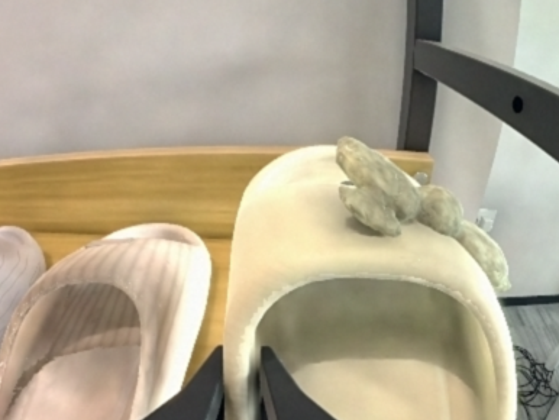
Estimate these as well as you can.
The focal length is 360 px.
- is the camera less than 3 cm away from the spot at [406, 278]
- Nope
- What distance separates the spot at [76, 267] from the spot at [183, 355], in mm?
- They're about 76 mm apart.
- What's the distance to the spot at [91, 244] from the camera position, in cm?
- Its depth is about 20 cm.
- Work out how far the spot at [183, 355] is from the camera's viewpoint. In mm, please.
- 184 mm.
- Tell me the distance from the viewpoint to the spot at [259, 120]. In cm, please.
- I'd say 31 cm.
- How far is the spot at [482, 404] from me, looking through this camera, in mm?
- It's 92 mm away.
